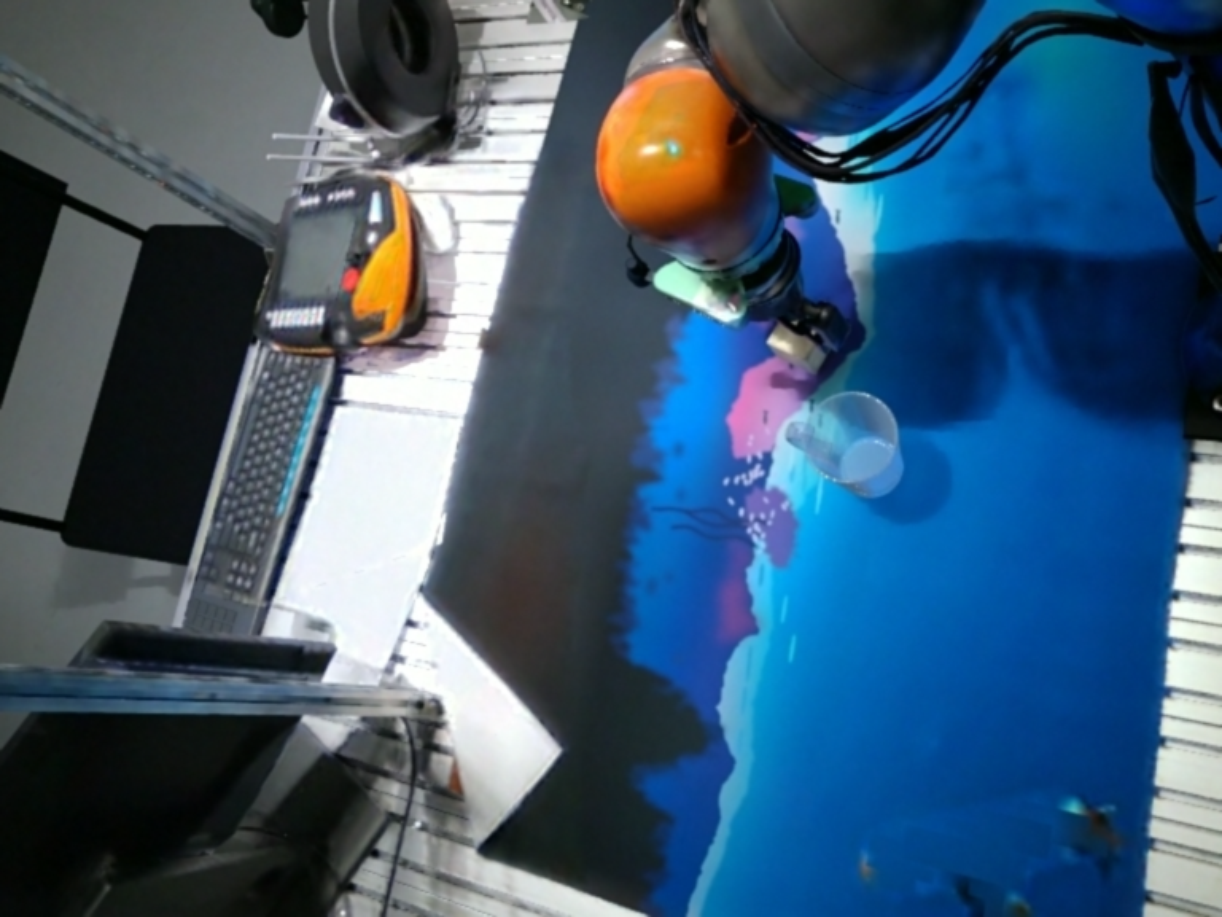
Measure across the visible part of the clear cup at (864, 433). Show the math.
True size ≈ 9.0 cm
Edge pixels: (821, 475), (889, 411)
Apparent size = √((889 - 821)² + (475 - 411)²) = 93 px
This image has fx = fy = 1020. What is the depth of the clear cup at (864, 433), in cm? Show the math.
Distance from the camera = focal length × true size / apparent size = 1020 × 9.0 / 93 = 98.7 cm
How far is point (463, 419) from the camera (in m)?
1.338
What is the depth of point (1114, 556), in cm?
98.8
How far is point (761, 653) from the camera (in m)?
1.096
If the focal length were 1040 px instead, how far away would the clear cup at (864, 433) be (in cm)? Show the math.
Distance from the camera = focal length × true size / apparent size = 1040 × 9.0 / 93 = 100.6 cm
